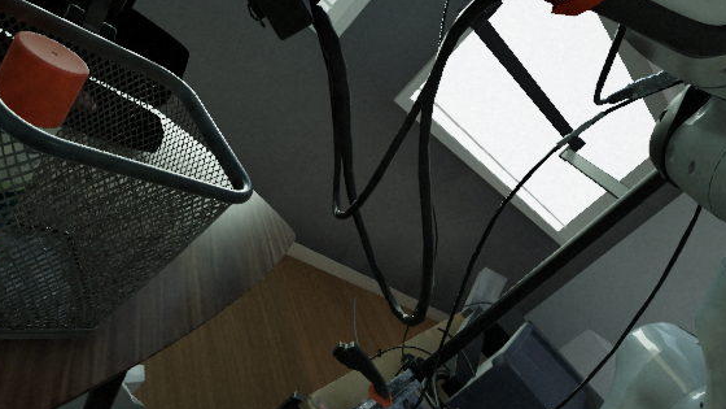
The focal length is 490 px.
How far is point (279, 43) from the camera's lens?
77.78 inches

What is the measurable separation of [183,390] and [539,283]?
45.85 inches

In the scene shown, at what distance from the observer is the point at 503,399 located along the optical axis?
0.92m

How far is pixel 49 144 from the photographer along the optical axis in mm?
133

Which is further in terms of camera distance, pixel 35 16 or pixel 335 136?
pixel 335 136

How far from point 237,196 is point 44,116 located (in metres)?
0.08

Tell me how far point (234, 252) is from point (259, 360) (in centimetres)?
165.7

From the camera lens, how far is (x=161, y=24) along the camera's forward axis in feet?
5.81

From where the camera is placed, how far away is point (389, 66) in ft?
7.30

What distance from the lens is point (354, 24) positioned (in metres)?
2.04

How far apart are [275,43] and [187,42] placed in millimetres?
338

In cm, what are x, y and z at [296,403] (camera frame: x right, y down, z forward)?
(-10.8, 31.7, 76.4)

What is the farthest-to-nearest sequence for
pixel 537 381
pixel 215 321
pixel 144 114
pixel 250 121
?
pixel 250 121 > pixel 215 321 > pixel 537 381 > pixel 144 114

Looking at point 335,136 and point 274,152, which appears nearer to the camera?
point 335,136

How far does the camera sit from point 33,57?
0.17 m

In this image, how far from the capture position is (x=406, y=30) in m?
2.15

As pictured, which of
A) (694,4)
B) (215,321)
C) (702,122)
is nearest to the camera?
(694,4)

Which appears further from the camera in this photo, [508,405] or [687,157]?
[508,405]

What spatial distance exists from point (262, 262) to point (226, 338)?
1.59 metres

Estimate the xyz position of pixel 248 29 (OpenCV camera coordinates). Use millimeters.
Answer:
(-445, -670, 1896)

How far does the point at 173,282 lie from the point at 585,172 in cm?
93.6

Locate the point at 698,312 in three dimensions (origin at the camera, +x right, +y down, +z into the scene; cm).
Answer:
(36.3, 11.8, 55.1)

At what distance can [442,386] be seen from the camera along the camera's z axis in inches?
41.22
